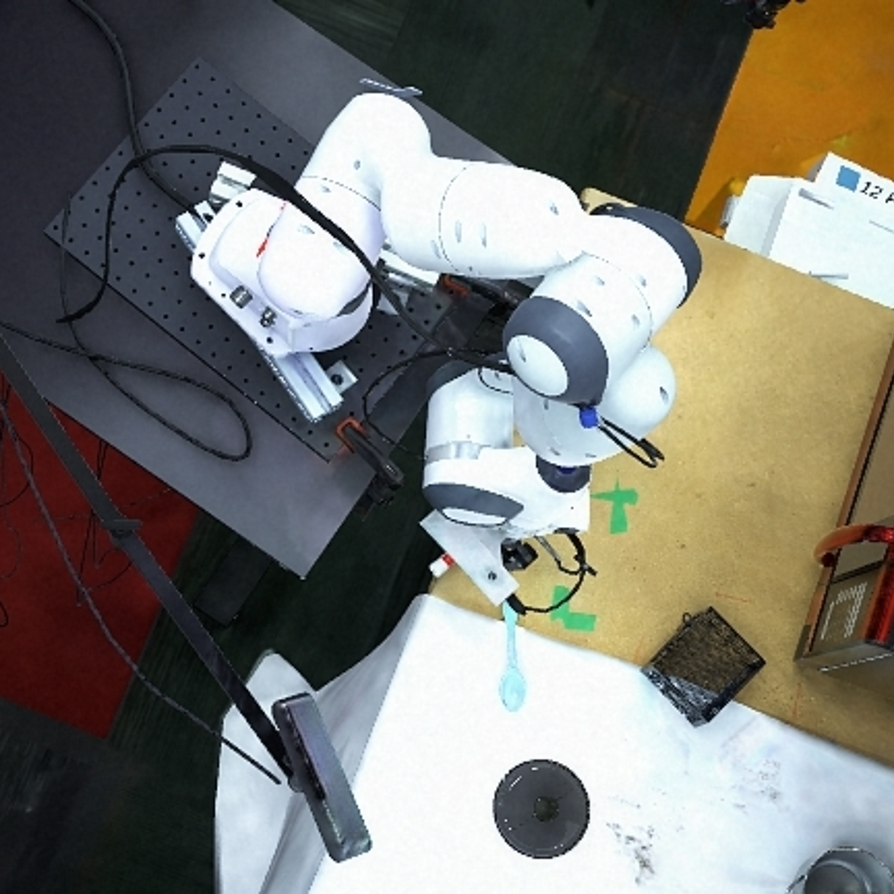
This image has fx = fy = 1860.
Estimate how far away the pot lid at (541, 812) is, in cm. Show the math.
Actual size ≈ 12.2 cm
Edges: (541, 760), (541, 858)
Size in pixels = 858 - 760 = 98 px
Depth = focal length · actual size / size in pixels = 1860 · 12.2 / 98 = 231.6 cm
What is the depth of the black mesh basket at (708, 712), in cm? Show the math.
Actual size ≈ 12.2 cm
Edges: (668, 701), (736, 633)
Size in pixels = √((736 - 668)² + (701 - 633)²) = 96 px
Depth = focal length · actual size / size in pixels = 1860 · 12.2 / 96 = 236.4 cm
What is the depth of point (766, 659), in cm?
239.8
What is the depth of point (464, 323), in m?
2.340
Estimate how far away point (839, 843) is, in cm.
235.8
